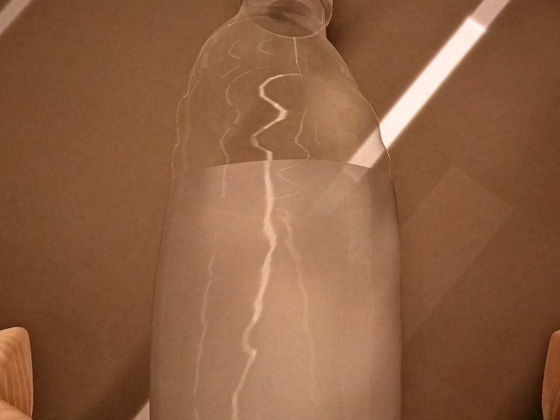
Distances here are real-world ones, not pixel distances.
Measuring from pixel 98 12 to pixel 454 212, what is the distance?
15.2cm

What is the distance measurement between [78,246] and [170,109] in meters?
0.059

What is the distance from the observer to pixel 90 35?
220mm

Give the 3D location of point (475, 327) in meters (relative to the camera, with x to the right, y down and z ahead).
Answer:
(0.060, 0.036, 0.179)

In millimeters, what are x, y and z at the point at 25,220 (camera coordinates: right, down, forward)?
(-92, 4, 209)

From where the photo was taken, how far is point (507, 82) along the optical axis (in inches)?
7.57

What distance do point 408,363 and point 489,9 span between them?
0.122 meters

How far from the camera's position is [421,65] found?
0.198m

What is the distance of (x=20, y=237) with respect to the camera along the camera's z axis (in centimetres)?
20.8

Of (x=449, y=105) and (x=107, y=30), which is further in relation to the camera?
(x=107, y=30)

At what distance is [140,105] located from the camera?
0.211 m

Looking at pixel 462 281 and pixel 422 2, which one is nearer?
pixel 462 281

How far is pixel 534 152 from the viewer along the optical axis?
186 mm

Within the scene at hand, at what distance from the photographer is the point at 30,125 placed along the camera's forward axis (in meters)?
0.217

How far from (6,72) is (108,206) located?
71mm

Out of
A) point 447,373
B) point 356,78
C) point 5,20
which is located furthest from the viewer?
point 5,20

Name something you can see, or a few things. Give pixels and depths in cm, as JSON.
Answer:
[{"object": "clear plastic bottle", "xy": [281, 267], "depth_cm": 12.9}]

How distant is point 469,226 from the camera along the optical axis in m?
0.185
